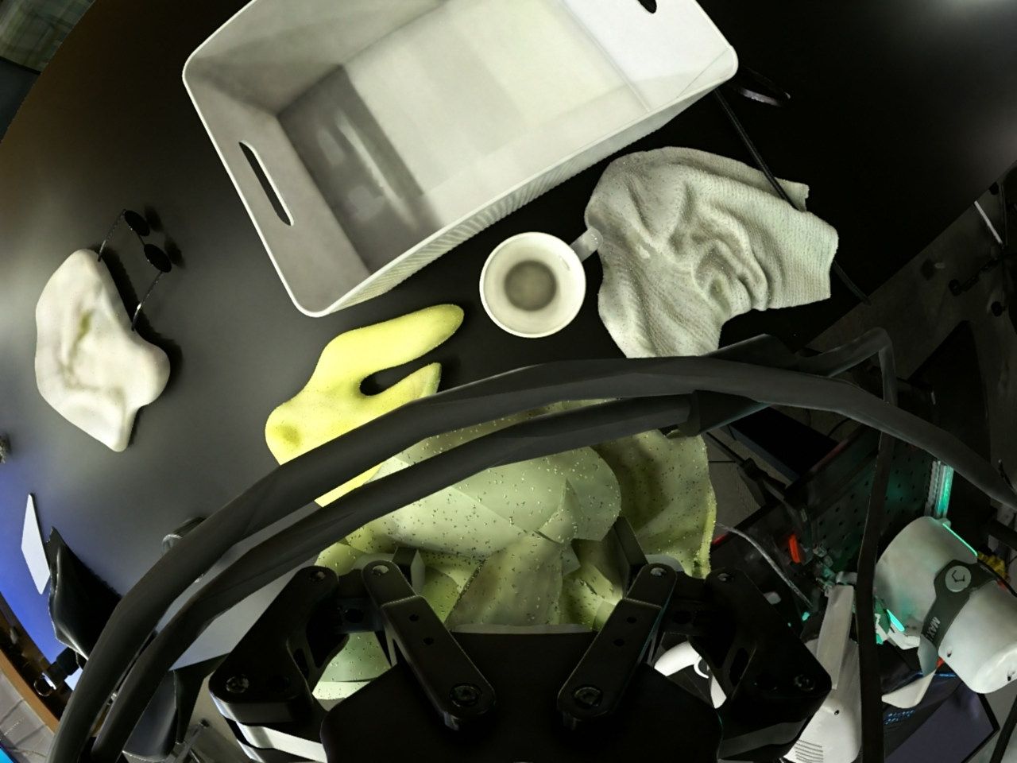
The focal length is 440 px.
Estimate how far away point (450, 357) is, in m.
0.461
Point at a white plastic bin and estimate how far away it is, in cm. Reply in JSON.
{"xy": [404, 164], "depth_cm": 41.6}
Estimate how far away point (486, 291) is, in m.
0.346
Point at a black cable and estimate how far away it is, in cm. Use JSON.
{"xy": [778, 188], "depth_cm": 39.1}
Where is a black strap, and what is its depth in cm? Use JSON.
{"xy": [759, 77], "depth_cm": 37.7}
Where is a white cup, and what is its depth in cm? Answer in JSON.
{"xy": [540, 280], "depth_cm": 43.7}
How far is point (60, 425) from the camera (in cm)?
50.6
